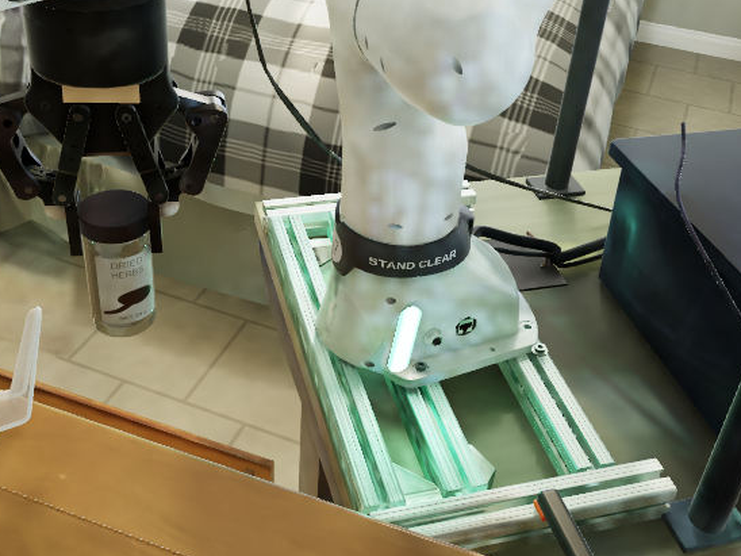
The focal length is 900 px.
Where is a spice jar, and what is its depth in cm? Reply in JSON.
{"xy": [127, 309], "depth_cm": 57.3}
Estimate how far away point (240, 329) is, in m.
2.111
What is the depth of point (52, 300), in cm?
214.4
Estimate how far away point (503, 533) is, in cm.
74.4
